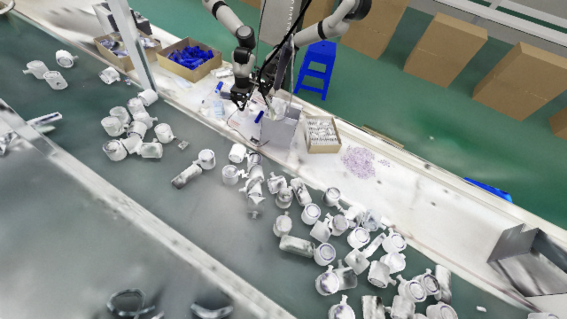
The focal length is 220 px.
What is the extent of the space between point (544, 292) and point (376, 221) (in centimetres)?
49.0

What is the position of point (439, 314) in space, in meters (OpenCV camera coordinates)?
(0.419, 0.415, 0.595)

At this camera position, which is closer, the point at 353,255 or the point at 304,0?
the point at 353,255

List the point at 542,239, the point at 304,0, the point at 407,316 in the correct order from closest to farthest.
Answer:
the point at 407,316
the point at 542,239
the point at 304,0

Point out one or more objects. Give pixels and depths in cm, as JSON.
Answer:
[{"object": "blue stool", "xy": [327, 57], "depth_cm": 193.9}, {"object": "white cylinder", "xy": [327, 254], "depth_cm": 64.3}]

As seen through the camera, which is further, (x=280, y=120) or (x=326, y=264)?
(x=280, y=120)

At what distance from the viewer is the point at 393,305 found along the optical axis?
0.613 m

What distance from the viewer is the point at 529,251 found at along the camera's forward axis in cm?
63.2

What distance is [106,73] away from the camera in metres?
0.951

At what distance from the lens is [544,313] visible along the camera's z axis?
64.8 cm

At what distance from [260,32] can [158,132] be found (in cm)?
69.0

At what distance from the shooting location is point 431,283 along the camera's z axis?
641mm

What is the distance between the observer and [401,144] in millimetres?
1597

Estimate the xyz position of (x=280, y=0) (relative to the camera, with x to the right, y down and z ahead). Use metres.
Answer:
(-0.013, -0.677, 0.944)

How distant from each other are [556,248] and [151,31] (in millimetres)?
1897

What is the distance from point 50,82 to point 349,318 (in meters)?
1.356

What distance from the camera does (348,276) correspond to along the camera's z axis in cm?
61.7

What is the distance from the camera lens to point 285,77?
135.4 centimetres
